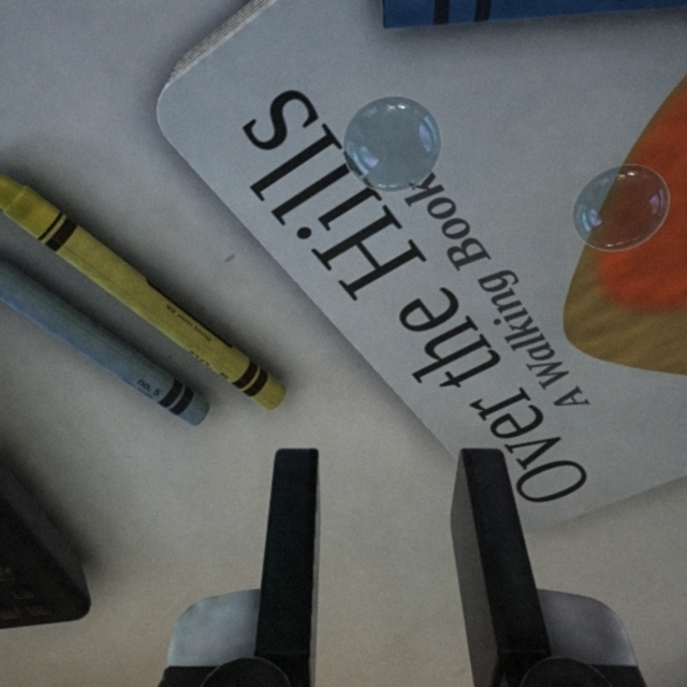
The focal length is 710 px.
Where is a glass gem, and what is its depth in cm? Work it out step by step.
Pixel: (400, 133)
Endpoints: (356, 179), (427, 108)
Apparent span = sqrt((427 - 356)**2 + (179 - 108)**2) = 100 px
Actual span ~ 1.8 cm
Distance from the camera = focal length * actual span / apparent span = 710 * 1.8 / 100 = 12.8 cm
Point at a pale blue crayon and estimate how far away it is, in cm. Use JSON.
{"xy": [47, 305], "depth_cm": 17.1}
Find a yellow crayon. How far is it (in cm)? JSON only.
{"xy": [11, 196], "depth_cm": 15.2}
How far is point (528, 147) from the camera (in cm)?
13.5
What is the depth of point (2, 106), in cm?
14.7
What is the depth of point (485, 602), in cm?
10.0
